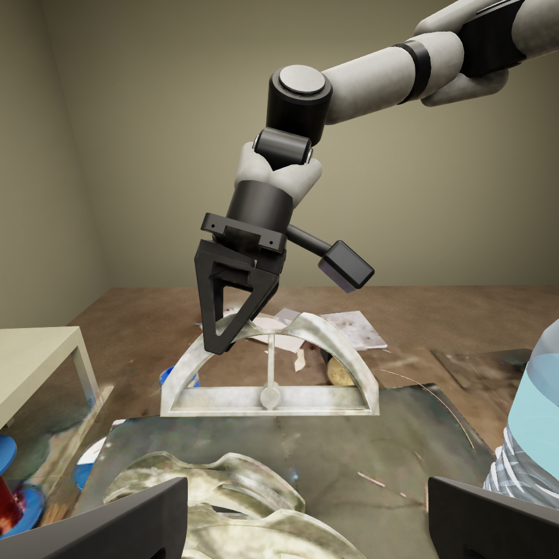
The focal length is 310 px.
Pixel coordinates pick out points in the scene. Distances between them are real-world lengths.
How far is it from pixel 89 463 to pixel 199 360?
2.944 feet

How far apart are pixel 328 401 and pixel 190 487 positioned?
12.9cm

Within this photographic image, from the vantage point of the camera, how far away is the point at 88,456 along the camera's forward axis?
88.8 cm

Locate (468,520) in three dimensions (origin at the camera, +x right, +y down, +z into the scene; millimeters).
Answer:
(37, 47, 60)

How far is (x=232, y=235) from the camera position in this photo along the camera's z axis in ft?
0.838

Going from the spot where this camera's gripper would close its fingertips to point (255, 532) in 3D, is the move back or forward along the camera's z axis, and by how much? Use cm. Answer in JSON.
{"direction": "forward", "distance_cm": 13.7}

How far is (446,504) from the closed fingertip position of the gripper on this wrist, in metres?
0.031

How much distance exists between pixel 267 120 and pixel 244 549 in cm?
37.1

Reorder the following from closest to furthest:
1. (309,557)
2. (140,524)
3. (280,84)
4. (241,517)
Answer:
1. (140,524)
2. (309,557)
3. (241,517)
4. (280,84)

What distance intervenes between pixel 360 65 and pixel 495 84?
205 millimetres

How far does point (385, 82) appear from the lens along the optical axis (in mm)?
339

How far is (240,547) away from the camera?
20.5 centimetres

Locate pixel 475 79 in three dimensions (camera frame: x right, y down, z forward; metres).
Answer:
(0.249, -0.254, 0.394)

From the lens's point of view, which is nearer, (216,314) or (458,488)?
(458,488)

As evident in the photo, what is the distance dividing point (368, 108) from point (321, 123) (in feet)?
0.244

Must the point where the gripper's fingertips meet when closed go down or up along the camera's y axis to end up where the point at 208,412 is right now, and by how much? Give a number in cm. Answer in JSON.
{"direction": "down", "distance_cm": 4.9}

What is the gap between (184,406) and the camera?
25.5 cm

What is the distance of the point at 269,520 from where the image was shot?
0.702 feet

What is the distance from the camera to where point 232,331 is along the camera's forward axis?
0.247 meters

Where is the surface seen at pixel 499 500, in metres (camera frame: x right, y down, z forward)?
(0.038, 0.038, 0.054)

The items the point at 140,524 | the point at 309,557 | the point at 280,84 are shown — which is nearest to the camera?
the point at 140,524

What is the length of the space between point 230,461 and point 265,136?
0.952 ft

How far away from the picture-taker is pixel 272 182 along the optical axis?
0.270 meters

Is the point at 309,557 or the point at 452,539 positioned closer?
the point at 452,539

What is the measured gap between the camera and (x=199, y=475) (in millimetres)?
255

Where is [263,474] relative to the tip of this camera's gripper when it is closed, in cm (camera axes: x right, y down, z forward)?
(-2.1, 10.8, 18.4)

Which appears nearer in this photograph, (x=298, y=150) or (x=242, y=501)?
(x=242, y=501)
